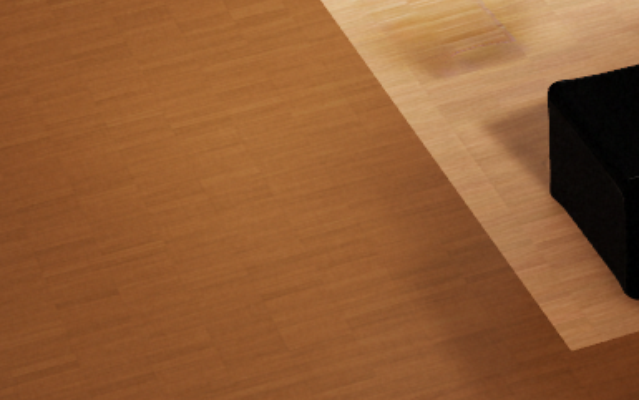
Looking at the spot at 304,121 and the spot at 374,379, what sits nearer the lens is the spot at 374,379.
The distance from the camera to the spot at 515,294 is 454 centimeters.
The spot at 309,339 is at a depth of 449 centimeters.
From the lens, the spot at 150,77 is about 528 centimeters away.
